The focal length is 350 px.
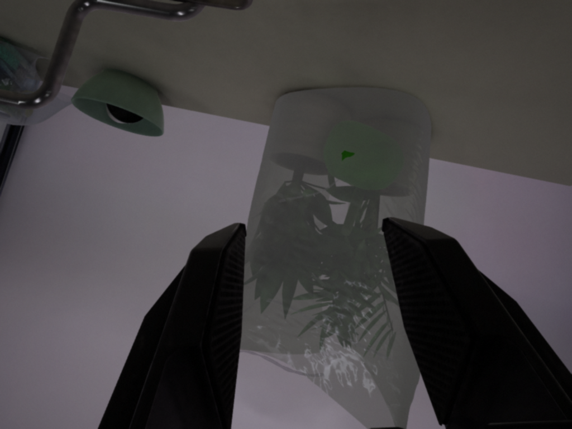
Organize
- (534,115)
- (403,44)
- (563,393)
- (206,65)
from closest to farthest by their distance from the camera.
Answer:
(563,393) < (403,44) < (534,115) < (206,65)

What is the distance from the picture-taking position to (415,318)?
8.0 centimetres

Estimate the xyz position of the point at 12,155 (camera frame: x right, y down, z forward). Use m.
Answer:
(-0.699, -0.150, 0.900)

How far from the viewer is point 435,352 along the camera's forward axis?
7.0 cm

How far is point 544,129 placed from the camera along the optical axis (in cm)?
39.8

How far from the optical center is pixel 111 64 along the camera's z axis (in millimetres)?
503

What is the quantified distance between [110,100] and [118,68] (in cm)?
6.1

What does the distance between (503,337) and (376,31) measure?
0.31 m

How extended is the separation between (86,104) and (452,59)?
524mm

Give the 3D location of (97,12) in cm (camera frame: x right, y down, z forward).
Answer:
(-20.3, -21.7, 38.0)

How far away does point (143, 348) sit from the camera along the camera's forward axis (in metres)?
0.06

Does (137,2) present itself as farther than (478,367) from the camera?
Yes

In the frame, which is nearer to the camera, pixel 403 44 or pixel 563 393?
pixel 563 393

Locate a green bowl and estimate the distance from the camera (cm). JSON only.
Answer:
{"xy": [111, 87], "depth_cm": 49.1}

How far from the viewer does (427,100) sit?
397 millimetres

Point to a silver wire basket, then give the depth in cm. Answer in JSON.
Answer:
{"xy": [44, 90], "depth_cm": 9.3}

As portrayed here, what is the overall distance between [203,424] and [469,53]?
0.34m

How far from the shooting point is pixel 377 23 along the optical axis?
29.6cm

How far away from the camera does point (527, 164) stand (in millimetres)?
501
